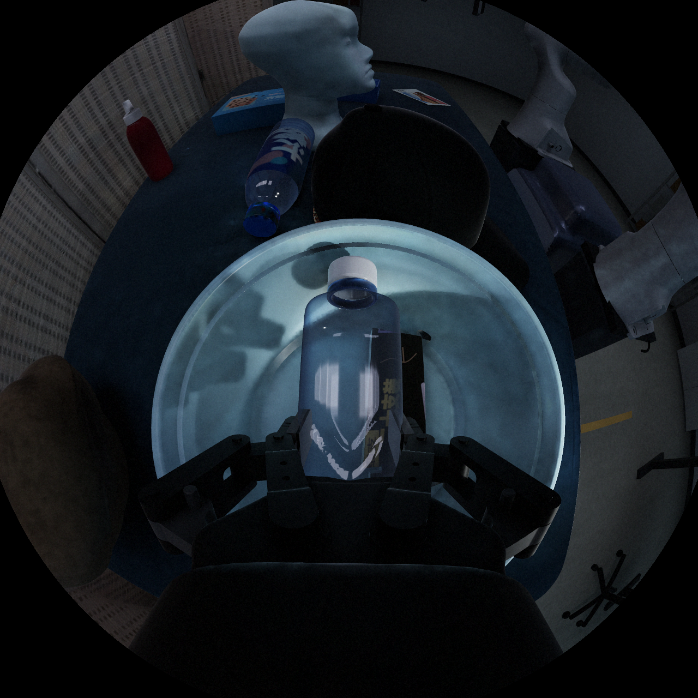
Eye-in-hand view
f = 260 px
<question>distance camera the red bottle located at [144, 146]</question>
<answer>About 23.3 cm</answer>
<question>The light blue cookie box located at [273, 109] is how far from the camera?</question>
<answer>About 32.5 cm</answer>
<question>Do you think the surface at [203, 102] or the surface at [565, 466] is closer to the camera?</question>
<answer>The surface at [565, 466]</answer>
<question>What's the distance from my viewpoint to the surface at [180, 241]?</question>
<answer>About 26.5 cm</answer>
